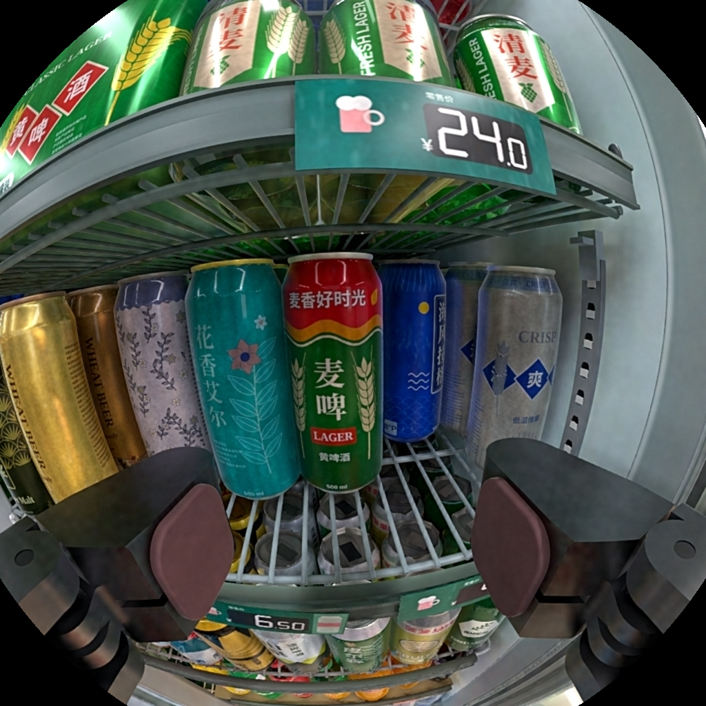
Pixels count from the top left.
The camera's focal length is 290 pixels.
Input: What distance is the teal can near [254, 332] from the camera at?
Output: 15.6 centimeters
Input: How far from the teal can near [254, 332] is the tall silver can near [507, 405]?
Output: 17.2 centimeters
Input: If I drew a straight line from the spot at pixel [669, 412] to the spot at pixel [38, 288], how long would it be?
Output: 52.0 centimeters
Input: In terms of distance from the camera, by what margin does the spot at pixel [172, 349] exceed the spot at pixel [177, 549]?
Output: 11.8 centimeters
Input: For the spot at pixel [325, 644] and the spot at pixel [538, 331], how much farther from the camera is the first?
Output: 3.0 centimeters
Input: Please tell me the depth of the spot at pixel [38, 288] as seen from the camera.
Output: 16.7 centimeters
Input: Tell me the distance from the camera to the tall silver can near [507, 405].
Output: 18.0 centimeters
